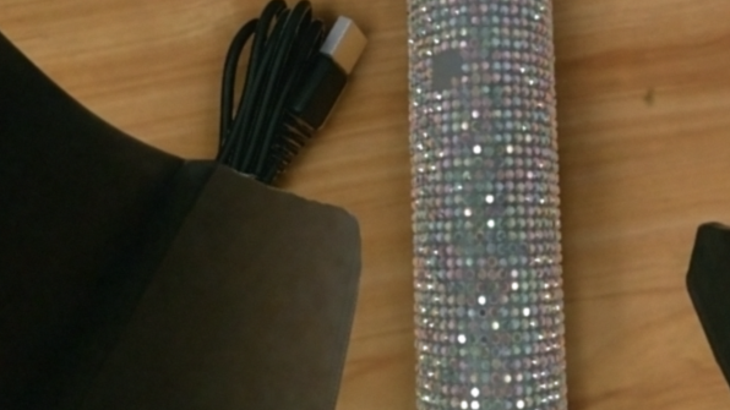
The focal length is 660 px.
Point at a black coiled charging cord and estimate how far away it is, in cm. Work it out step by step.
Position in the image: (314, 81)
Edge pixels: (225, 62), (330, 113)
Span in pixels = √((330 - 225)² + (113 - 62)²) = 117 px
Physical span ≈ 3.1 cm
Distance = focal length × physical span / span in pixels = 660 × 3.1 / 117 = 17.5 cm
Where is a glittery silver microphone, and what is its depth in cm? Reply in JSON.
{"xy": [490, 211], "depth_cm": 14.7}
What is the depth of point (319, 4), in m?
0.197
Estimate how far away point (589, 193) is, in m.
0.188
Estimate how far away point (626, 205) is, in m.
0.187
